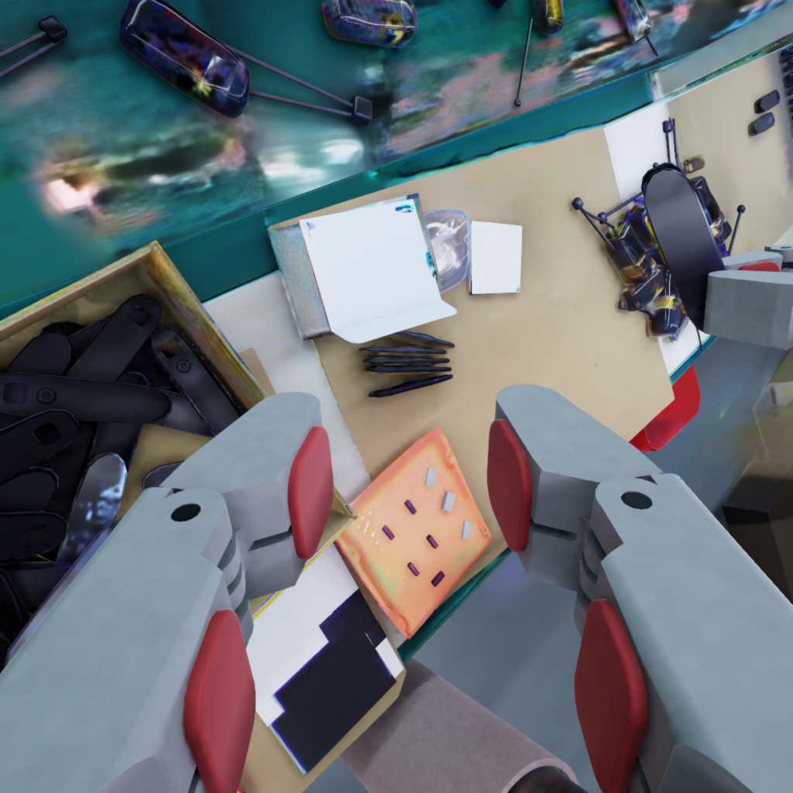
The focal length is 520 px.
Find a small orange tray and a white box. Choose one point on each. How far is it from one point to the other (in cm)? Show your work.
Small orange tray: pixel (409, 547), depth ~ 50.9 cm
White box: pixel (333, 283), depth ~ 41.5 cm
Gap across the image ~ 24.7 cm
Depth gap = 50.9 - 41.5 = 9.4 cm
Straight-line distance = sqrt(gap across the image**2 + depth gap**2) = sqrt(24.7**2 + 9.4**2) = 26.4 cm
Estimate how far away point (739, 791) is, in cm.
6.1
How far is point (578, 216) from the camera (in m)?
0.69
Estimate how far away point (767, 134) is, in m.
1.03
